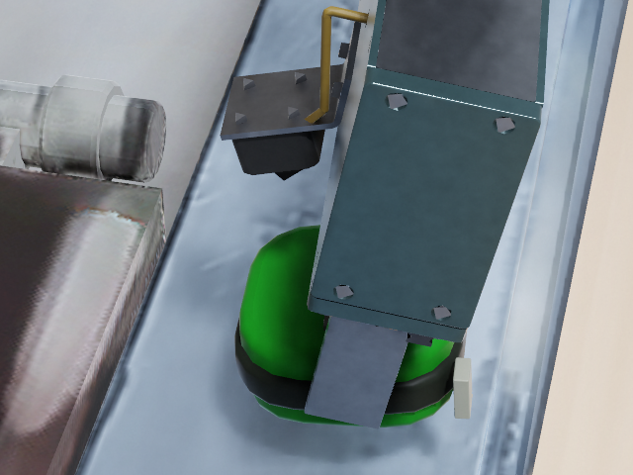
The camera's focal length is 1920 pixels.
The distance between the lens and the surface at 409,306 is 0.509 m.
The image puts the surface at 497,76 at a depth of 0.468 m.
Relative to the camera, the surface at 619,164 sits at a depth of 0.741 m.
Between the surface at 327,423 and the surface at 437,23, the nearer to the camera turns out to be the surface at 437,23.
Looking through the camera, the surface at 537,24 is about 0.486 m away.
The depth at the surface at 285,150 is 0.562 m.
